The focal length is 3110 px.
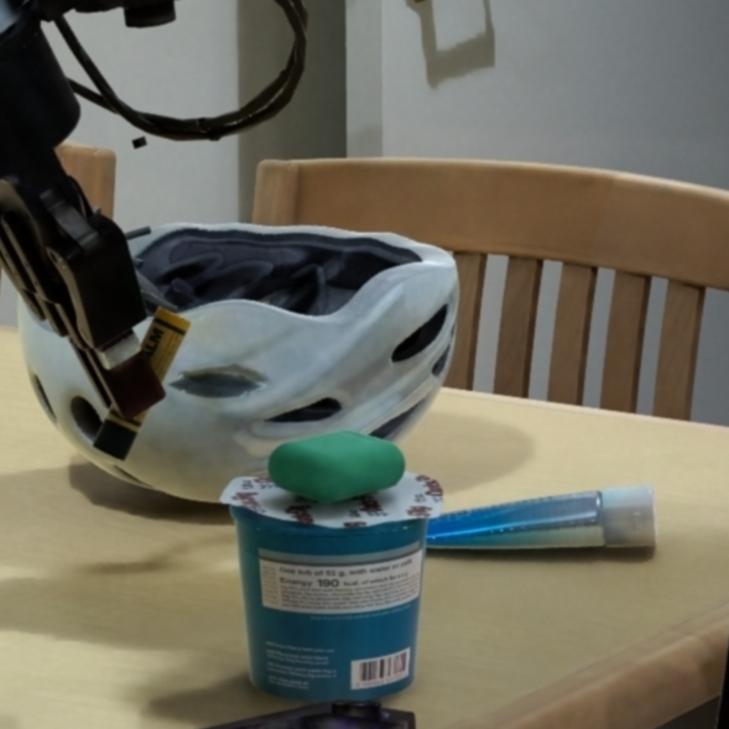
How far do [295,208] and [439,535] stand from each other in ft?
2.37

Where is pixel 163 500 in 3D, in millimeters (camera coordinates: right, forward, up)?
(-108, 1676, -73)

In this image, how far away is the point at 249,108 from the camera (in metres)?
1.35

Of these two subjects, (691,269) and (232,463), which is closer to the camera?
(232,463)

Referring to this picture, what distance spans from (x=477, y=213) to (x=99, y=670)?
2.851 feet

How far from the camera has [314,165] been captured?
224.0cm

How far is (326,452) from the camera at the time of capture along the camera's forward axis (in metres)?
1.32

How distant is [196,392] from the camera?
1.58 m

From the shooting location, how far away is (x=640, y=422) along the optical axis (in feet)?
6.09

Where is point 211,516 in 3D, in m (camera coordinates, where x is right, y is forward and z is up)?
(-0.081, 1.641, -0.080)

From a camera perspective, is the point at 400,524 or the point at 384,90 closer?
the point at 400,524

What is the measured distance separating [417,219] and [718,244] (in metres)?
0.25

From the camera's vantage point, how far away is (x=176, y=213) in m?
3.19

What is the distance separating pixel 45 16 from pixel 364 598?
0.914 ft

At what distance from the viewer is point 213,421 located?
1.58 m

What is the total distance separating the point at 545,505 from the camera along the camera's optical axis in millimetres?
1563

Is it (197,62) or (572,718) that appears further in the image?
(197,62)
